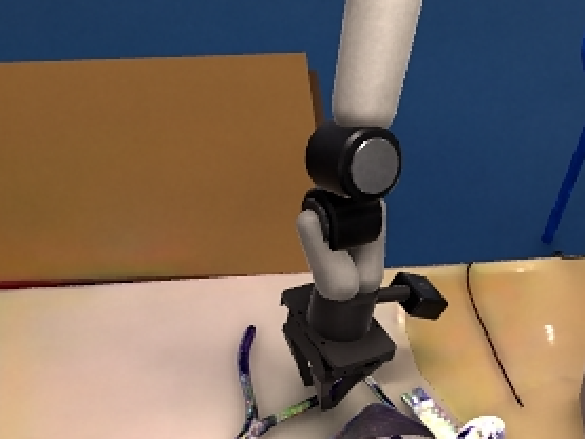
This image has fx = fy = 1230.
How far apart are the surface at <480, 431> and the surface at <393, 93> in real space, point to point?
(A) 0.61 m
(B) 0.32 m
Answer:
B
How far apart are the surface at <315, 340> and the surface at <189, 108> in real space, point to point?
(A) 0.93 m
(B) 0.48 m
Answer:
A
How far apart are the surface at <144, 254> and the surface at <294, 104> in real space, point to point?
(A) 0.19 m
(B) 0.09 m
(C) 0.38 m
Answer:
C
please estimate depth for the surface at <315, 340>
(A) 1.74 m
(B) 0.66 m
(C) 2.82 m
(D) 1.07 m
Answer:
D
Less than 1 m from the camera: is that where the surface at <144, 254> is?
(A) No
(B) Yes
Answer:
A
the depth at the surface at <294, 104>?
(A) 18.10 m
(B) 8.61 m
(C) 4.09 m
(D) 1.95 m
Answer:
D
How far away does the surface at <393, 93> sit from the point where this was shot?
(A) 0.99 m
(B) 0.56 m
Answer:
A
